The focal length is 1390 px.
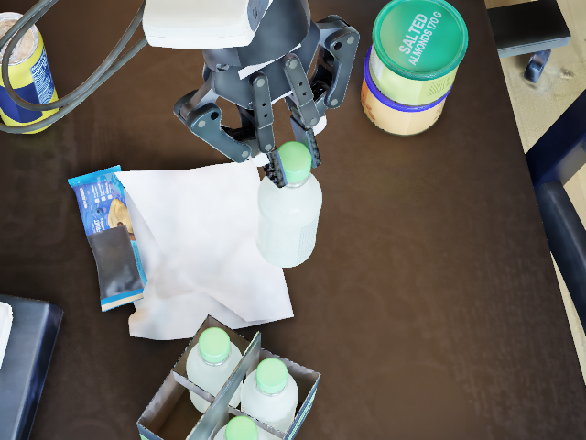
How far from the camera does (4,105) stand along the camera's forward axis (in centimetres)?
130.7

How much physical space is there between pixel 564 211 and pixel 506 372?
0.185 metres

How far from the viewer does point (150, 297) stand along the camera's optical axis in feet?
4.239

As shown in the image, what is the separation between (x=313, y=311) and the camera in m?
1.309

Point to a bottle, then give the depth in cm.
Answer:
(291, 224), 103.1 cm

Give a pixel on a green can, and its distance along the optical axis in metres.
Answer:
(403, 93), 1.299 metres

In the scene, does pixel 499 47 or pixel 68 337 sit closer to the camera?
pixel 68 337

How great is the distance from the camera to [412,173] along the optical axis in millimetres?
1365

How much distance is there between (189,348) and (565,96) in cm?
120.1

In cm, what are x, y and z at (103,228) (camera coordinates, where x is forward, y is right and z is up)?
(131.8, -18.0, -0.8)

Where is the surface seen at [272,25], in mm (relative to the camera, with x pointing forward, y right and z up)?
(860, -13, 120)

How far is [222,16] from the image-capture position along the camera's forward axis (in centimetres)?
79.3

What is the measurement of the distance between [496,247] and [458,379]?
13.7 centimetres

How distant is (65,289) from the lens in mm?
1307

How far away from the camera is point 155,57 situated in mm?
1399

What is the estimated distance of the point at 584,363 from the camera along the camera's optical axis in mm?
2074

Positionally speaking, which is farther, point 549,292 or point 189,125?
point 549,292

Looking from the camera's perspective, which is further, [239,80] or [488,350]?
[488,350]

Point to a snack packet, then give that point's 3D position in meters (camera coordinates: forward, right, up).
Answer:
(109,216), at (1.322, -0.174, 0.003)

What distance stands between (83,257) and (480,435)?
1.332ft
